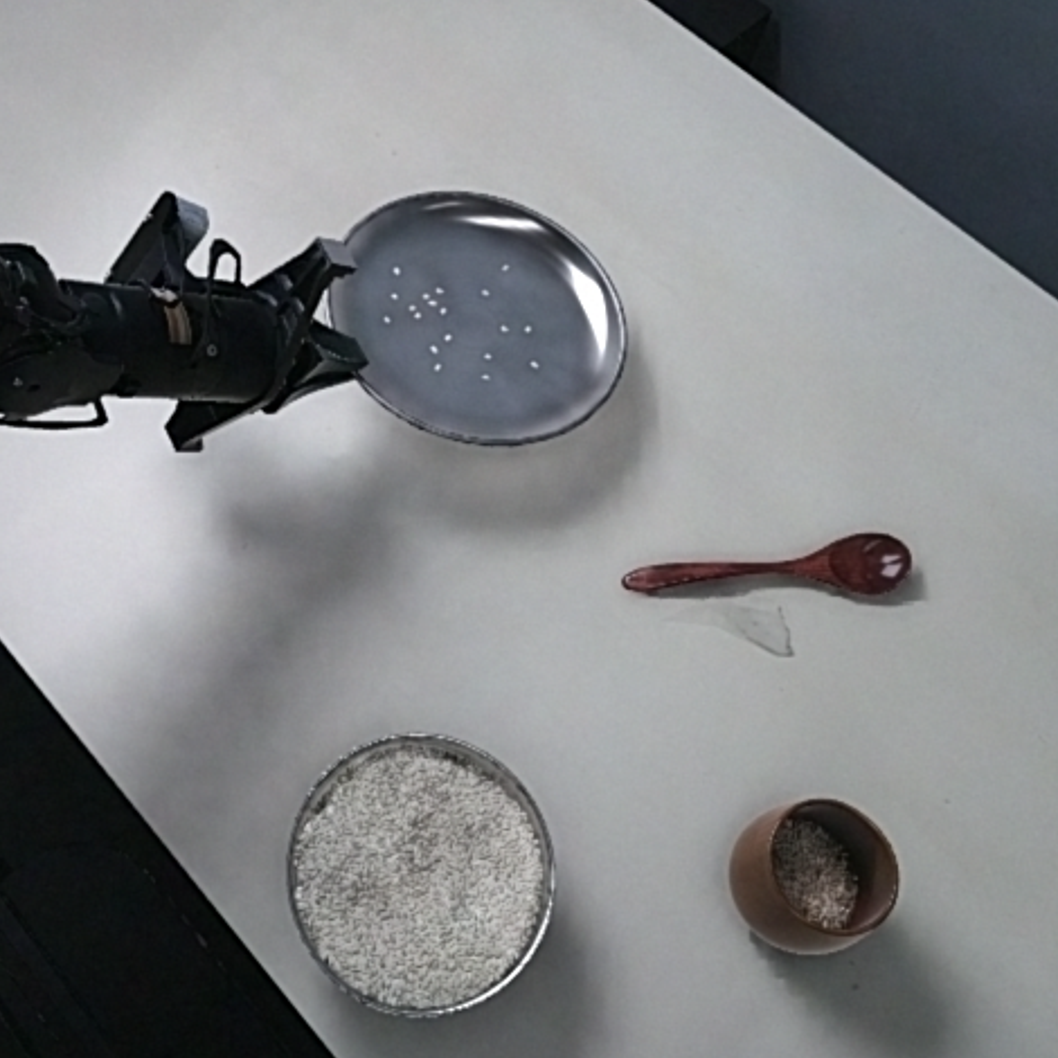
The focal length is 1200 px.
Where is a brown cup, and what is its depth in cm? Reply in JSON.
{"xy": [804, 867], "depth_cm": 63.9}
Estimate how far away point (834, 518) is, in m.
0.767
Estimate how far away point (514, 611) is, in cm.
73.4
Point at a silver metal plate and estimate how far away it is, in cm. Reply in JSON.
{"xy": [478, 314], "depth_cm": 78.2}
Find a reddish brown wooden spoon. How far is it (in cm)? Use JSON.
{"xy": [876, 559], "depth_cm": 74.9}
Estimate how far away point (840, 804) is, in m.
0.608
